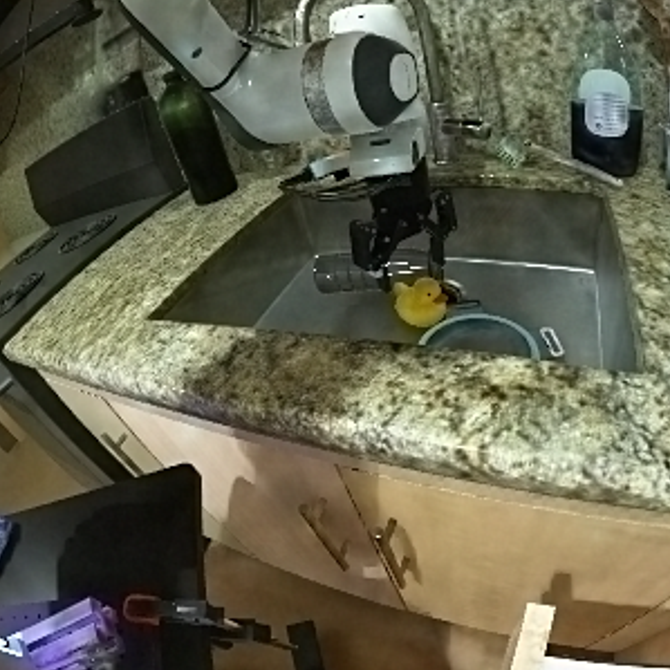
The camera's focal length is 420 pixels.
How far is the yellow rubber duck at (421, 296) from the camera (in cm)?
57.4
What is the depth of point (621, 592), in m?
0.41
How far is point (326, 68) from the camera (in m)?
0.26
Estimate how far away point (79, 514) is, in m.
0.42
